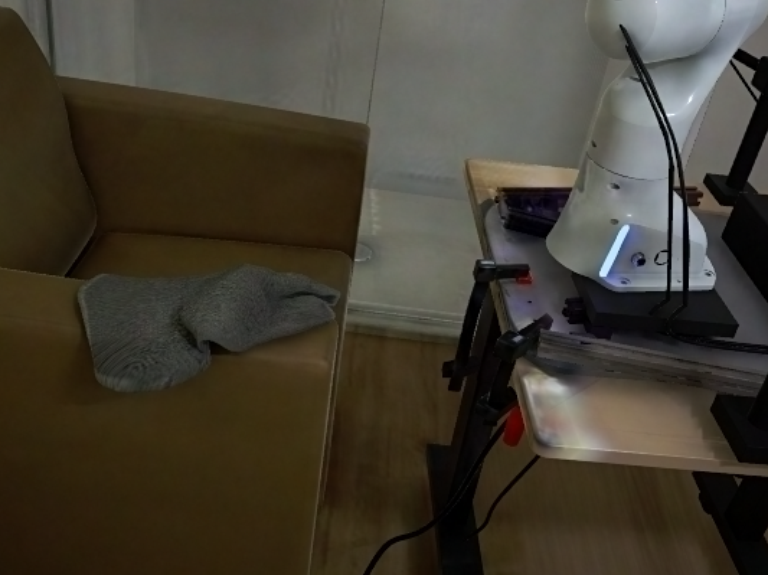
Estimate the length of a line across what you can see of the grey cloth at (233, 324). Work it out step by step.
True size ≈ 29.9 cm
Edge pixels: (87, 335), (334, 318)
Apparent size = sqrt((334 - 87)^2 + (335 - 318)^2) = 248 px
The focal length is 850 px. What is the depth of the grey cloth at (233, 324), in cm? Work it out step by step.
Distance = focal length * true size / apparent size = 850 * 29.9 / 248 = 102.5 cm
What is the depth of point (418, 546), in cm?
170.7
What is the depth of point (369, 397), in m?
2.08
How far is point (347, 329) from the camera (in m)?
2.29
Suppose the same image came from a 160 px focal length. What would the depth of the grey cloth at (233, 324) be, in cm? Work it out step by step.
Distance = focal length * true size / apparent size = 160 * 29.9 / 248 = 19.3 cm
